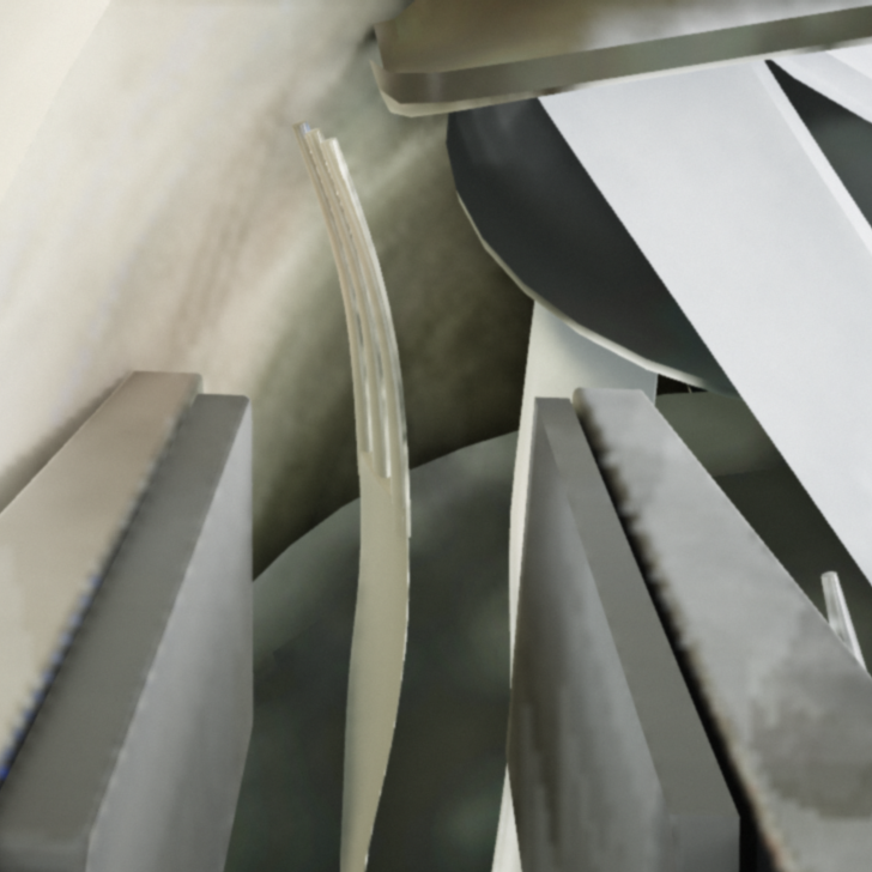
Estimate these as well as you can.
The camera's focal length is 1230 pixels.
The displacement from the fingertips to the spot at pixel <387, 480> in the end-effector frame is 0.0 cm to the right, 0.4 cm up and 0.5 cm forward.
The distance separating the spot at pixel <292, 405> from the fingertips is 5.1 cm.
